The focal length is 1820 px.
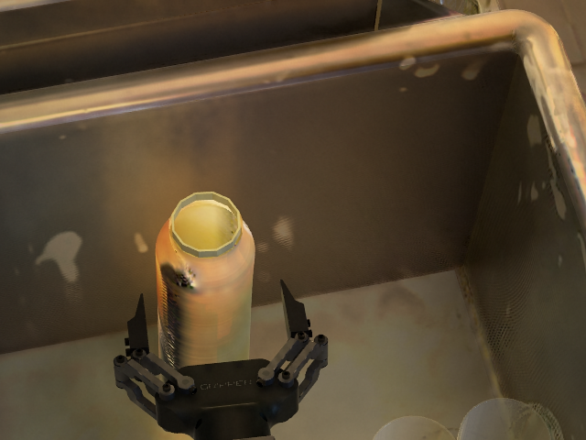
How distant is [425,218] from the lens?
139.7 centimetres

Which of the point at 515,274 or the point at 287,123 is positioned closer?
the point at 287,123

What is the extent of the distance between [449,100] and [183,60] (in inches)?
7.33

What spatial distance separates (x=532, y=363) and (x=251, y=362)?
0.24 meters

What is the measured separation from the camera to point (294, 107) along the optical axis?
3.995ft

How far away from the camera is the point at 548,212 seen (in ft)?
4.00

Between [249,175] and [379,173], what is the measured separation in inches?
3.99

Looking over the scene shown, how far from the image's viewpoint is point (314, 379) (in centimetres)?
121.4

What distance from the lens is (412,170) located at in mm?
1327

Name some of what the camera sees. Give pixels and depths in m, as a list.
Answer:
- large bottle (218, 330): 1.246 m

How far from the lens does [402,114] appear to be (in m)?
1.26

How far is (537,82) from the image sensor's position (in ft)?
3.92

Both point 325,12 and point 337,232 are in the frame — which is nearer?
point 325,12

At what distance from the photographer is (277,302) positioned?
57.61 inches

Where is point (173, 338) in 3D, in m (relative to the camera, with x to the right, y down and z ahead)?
(-0.083, 0.083, 1.270)

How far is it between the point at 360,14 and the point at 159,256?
0.21m

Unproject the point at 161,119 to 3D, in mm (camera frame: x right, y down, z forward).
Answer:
(-86, -66, 1193)
